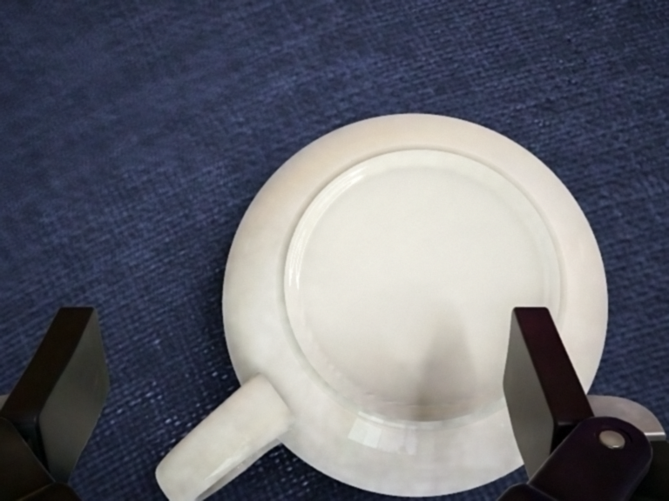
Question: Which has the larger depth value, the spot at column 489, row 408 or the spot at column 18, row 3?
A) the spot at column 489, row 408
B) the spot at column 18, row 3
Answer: B

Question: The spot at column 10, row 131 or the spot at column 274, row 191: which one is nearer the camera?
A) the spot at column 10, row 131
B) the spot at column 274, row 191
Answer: B

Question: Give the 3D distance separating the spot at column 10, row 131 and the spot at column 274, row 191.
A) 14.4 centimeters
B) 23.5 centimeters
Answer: A

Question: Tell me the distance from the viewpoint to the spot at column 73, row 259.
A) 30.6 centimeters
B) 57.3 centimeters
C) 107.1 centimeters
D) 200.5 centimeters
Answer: A

